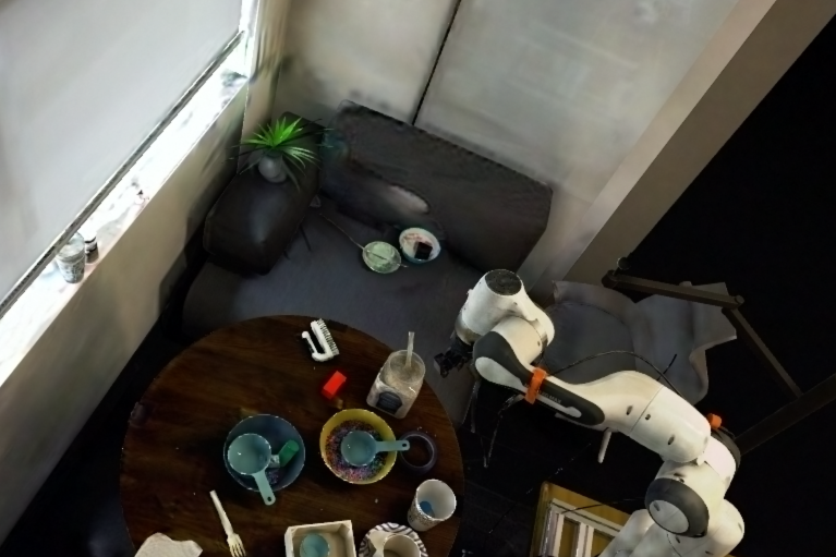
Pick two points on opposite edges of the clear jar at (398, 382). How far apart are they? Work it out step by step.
Actual size ≈ 9.9 cm
Edges: (379, 372), (418, 392)
Size in pixels = √((418 − 379)² + (392 − 372)²) = 44 px
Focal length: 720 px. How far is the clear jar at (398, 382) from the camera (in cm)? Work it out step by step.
Distance from the camera = focal length × actual size / size in pixels = 720 × 9.9 / 44 = 162.0 cm
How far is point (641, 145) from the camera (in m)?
2.67
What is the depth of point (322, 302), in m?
2.75
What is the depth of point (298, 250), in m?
2.86
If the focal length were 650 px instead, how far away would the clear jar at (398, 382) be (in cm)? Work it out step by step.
Distance from the camera = focal length × actual size / size in pixels = 650 × 9.9 / 44 = 146.2 cm
